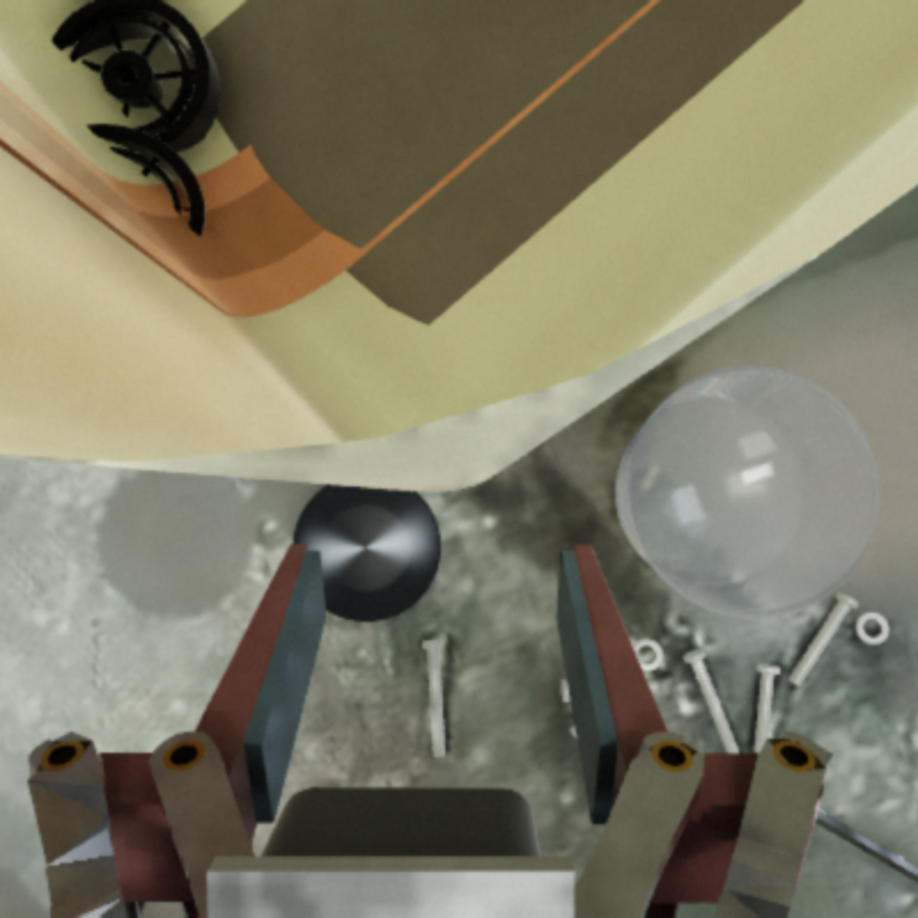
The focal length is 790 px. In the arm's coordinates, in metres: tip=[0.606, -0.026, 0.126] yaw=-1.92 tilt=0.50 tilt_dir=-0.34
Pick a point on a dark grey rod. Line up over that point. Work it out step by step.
Dark grey rod: at (889, 859)
Going straight down, the gripper lands at: (447, 555)
Gap right in the image: about 0.136 m
Gap up in the image: about -0.092 m
Image right, in the arm's axes = (cos(yaw), sin(yaw)) = (cos(-1.92), sin(-1.92)) = (-0.342, -0.940)
Image up, in the arm's axes = (-sin(yaw), cos(yaw)) = (0.940, -0.342)
Move = gap right * image right + gap up * image up = 0.136 * (-0.342, -0.940) + (-0.092) * (0.940, -0.342) = (-0.133, -0.096) m
Goal = tip + move = (0.606, -0.026) + (-0.133, -0.096) = (0.473, -0.122) m
Length of the move = sqrt((-0.133)^2 + (-0.096)^2) = 0.164 m
Lined up already (within 0.02 m)? 0.164 >= 0.02, so no
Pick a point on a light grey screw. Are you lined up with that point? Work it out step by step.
Light grey screw: at (701, 673)
Going straight down, the gripper lands at: (447, 555)
Gap right in the image: about 0.079 m
Gap up in the image: about -0.035 m
Image right, in the arm's axes = (cos(yaw), sin(yaw)) = (cos(-1.92), sin(-1.92)) = (-0.342, -0.940)
Image up, in the arm's axes = (-sin(yaw), cos(yaw)) = (0.940, -0.342)
Move = gap right * image right + gap up * image up = 0.079 * (-0.342, -0.940) + (-0.035) * (0.940, -0.342) = (-0.060, -0.062) m
Goal = tip + move = (0.606, -0.026) + (-0.060, -0.062) = (0.546, -0.088) m
Length of the move = sqrt((-0.060)^2 + (-0.062)^2) = 0.086 m
Lined up (within 0.02 m)? 0.086 >= 0.02, so no
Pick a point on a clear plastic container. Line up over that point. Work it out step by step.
Clear plastic container: at (740, 480)
Going straight down, the gripper lands at: (447, 555)
Gap right in the image: about 0.092 m
Gap up in the image: about 0.024 m
Image right, in the arm's axes = (cos(yaw), sin(yaw)) = (cos(-1.92), sin(-1.92)) = (-0.342, -0.940)
Image up, in the arm's axes = (-sin(yaw), cos(yaw)) = (0.940, -0.342)
Move = gap right * image right + gap up * image up = 0.092 * (-0.342, -0.940) + 0.024 * (0.940, -0.342) = (-0.009, -0.095) m
Goal = tip + move = (0.606, -0.026) + (-0.009, -0.095) = (0.597, -0.121) m
Length of the move = sqrt((-0.009)^2 + (-0.095)^2) = 0.095 m
Lined up already (within 0.02 m)? 0.095 >= 0.02, so no
